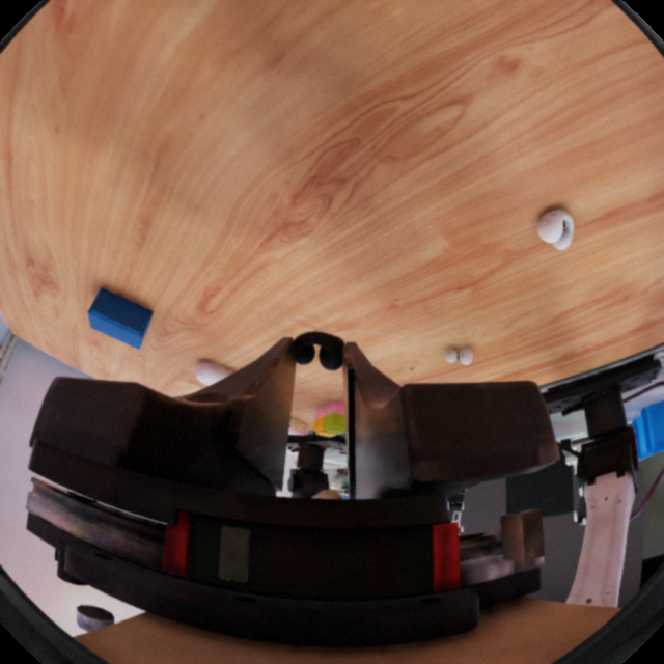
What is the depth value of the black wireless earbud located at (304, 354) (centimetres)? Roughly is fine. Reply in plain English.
About 14 cm.
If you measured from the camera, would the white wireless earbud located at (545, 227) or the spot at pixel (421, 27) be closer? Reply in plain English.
I'd say the spot at pixel (421, 27).
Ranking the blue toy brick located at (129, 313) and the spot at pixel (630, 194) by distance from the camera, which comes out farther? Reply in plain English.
The blue toy brick located at (129, 313) lies farther out.
